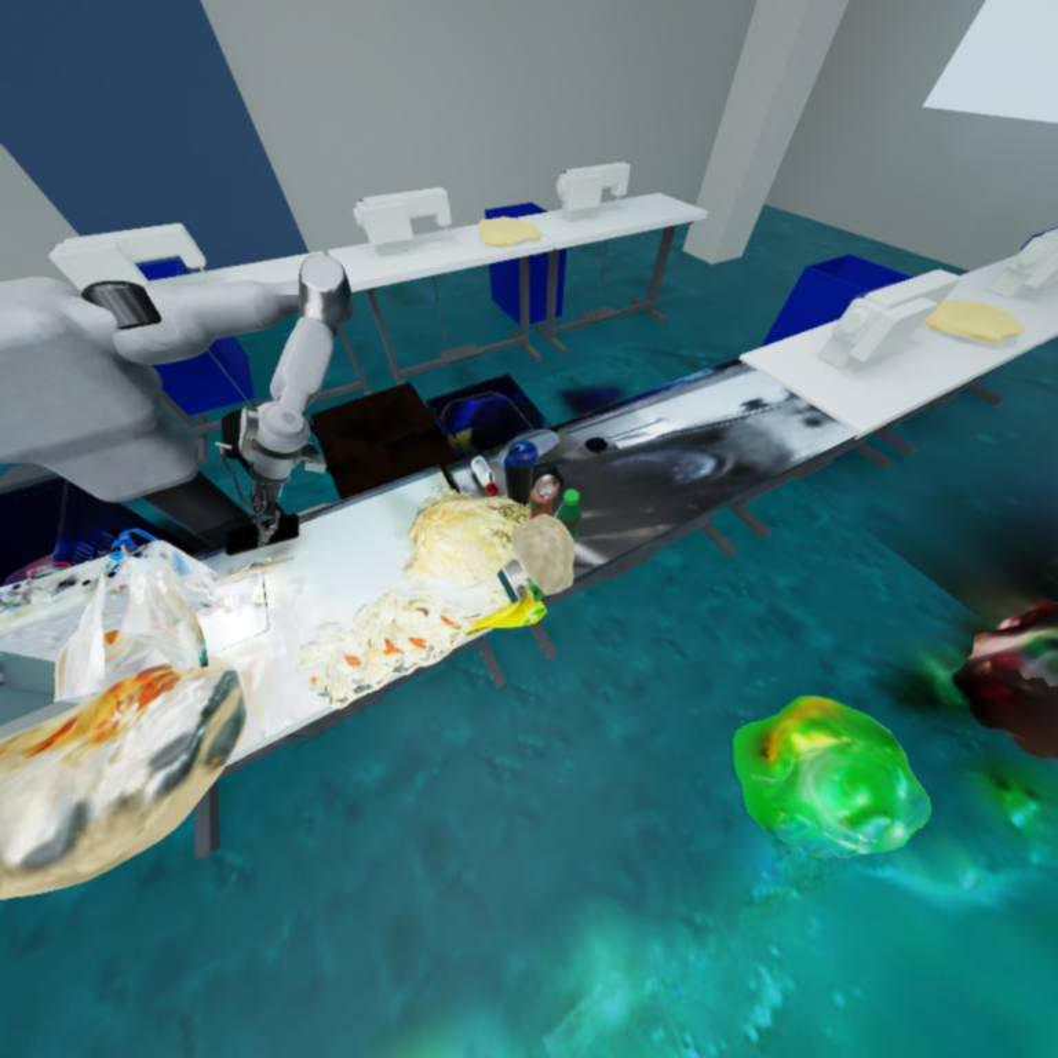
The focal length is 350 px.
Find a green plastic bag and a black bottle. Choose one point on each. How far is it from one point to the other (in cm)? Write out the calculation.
Green plastic bag: at (853, 799), depth ≈ 97.8 cm
Black bottle: at (517, 463), depth ≈ 81.1 cm
Offset across the image ≈ 131.8 cm
Depth offset = 97.8 - 81.1 = 16.7 cm
Straight-line distance = sqrt(offset across the image^2 + depth offset^2) = sqrt(131.8^2 + 16.7^2) = 132.9 cm
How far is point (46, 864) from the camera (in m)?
0.444
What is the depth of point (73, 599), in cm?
54.2
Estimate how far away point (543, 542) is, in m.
0.605
